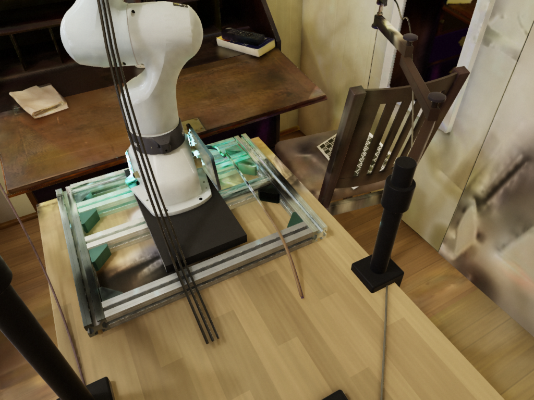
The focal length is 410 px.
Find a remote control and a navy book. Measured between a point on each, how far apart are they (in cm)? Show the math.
Remote control: pixel (255, 38), depth ≈ 143.7 cm
Navy book: pixel (239, 46), depth ≈ 146.9 cm
Offset in the image plane ≈ 6.0 cm
Depth offset = 146.9 − 143.7 = 3.2 cm
Distance = √(offset in the image plane² + depth offset²) = √(6.0² + 3.2²) = 6.8 cm
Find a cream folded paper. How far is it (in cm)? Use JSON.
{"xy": [39, 100], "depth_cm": 123.1}
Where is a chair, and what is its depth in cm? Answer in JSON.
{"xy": [329, 178], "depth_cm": 126.2}
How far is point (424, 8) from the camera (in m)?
1.406
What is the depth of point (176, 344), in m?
0.714
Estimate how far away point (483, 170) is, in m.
1.443
